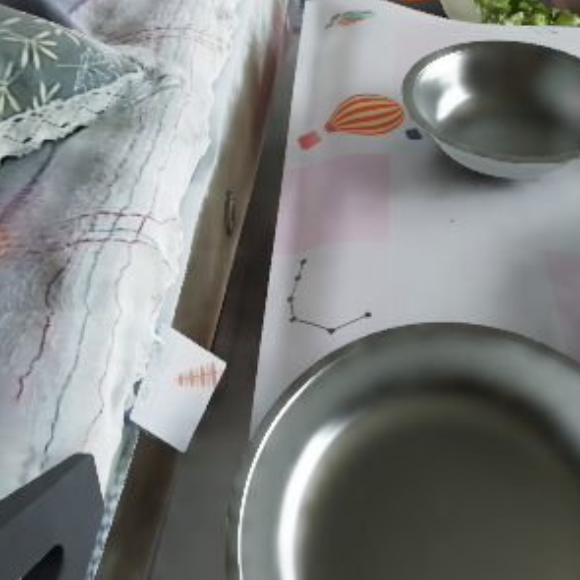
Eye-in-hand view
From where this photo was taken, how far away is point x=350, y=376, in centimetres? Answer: I'd estimate 31.8 centimeters.
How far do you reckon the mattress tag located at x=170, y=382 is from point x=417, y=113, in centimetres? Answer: About 23.9 centimeters apart.
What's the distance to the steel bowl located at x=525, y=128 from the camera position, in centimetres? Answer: Depth: 47.2 centimeters.
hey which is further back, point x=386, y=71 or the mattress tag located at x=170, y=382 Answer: Point x=386, y=71, I'd say.
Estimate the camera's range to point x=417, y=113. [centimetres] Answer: Its depth is about 42.5 centimeters.
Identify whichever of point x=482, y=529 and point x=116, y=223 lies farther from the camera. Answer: The more distant is point x=116, y=223.
